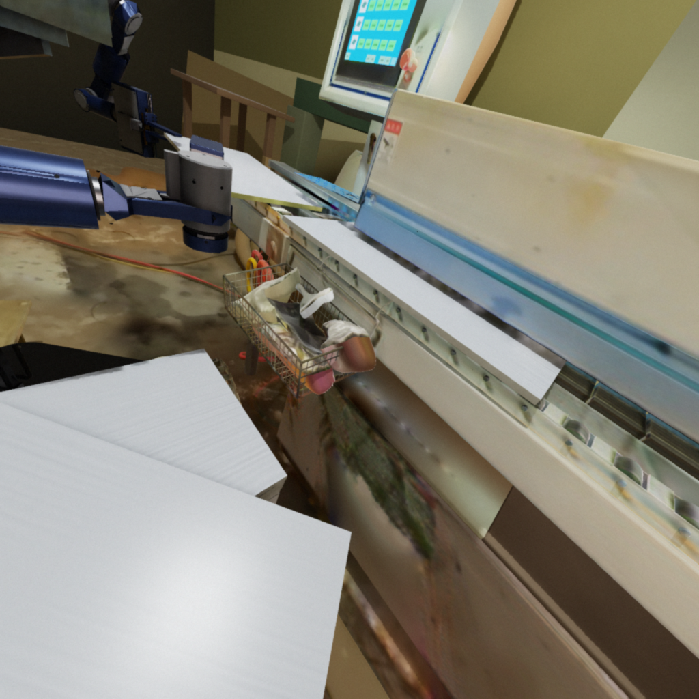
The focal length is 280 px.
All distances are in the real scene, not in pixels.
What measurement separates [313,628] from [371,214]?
56.8 centimetres

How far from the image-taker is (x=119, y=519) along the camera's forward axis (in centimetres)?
23.8

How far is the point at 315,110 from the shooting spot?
2.025 meters

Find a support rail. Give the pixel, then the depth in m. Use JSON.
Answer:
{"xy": [511, 433], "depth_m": 0.324}

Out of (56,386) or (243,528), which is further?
(56,386)

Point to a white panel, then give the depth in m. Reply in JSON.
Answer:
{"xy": [254, 174], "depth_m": 0.724}

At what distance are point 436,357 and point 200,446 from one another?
1.005ft

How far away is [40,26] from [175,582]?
569 millimetres

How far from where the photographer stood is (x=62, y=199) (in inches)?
9.46

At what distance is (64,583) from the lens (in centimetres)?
20.2

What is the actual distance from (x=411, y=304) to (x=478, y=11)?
2.358 feet

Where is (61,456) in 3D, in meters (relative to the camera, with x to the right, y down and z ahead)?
(-0.266, 0.098, 0.259)

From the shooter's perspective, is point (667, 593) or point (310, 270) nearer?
point (667, 593)

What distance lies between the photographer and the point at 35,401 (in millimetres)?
297

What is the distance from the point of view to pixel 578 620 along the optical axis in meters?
0.460

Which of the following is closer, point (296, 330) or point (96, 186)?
point (96, 186)

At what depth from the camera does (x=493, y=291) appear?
1.330 feet

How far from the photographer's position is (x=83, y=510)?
0.235 meters

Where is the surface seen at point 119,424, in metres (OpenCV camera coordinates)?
(-0.250, 0.081, 0.306)
